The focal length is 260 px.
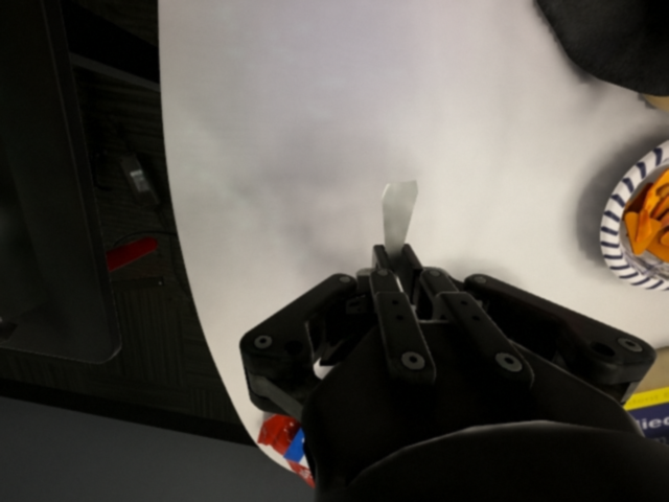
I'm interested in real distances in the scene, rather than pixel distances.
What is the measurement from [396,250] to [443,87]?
6.95 inches

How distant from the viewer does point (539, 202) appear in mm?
261

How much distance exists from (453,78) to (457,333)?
23.9 centimetres

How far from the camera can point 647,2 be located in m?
0.180

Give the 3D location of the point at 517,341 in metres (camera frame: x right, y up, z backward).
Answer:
(0.074, -0.036, -0.105)

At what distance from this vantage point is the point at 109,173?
109.0 centimetres

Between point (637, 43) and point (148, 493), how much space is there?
76.13 inches

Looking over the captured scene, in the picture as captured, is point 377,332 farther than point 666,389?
No

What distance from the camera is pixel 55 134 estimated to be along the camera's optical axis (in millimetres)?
187

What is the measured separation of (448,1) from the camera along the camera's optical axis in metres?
0.214

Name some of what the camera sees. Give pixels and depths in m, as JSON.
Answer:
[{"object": "cake server", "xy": [394, 223], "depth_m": 0.146}]

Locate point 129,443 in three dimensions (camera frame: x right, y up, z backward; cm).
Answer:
(-107.2, -100.7, -136.8)

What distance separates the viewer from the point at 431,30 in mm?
221

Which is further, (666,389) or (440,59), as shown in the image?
(666,389)

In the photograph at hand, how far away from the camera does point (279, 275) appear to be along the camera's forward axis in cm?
31.2

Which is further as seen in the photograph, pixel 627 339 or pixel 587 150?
pixel 587 150

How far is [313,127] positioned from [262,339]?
8.90 inches

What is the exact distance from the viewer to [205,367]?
1.415m
